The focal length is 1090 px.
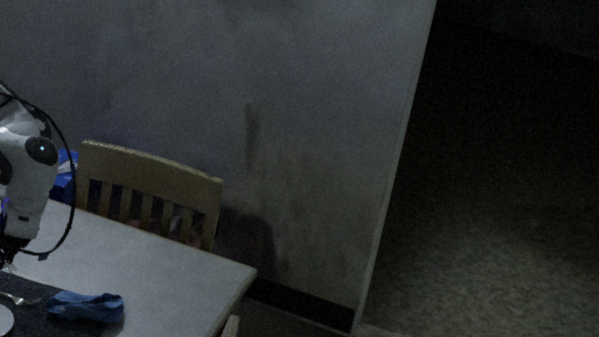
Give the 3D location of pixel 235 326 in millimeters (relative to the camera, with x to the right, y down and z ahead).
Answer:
(-139, 344, 2374)

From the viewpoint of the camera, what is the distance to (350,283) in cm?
371.3

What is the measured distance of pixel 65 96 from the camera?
12.457 ft

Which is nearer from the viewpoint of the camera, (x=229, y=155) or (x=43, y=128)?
(x=43, y=128)

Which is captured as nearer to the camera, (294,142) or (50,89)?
(294,142)

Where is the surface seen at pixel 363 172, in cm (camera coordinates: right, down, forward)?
(20.6, 1.3, 351.0)

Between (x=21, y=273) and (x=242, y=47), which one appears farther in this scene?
(x=242, y=47)

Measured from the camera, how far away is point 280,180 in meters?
3.634

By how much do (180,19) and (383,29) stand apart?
67.9cm

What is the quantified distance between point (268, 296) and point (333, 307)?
0.244 meters

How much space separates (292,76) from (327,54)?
147mm

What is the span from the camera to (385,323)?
12.861 ft

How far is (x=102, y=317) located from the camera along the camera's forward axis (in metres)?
2.475

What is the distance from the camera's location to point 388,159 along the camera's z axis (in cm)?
345.7

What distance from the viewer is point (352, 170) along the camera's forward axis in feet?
11.548

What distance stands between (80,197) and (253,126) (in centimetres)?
78.9

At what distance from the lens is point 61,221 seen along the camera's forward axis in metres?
2.835
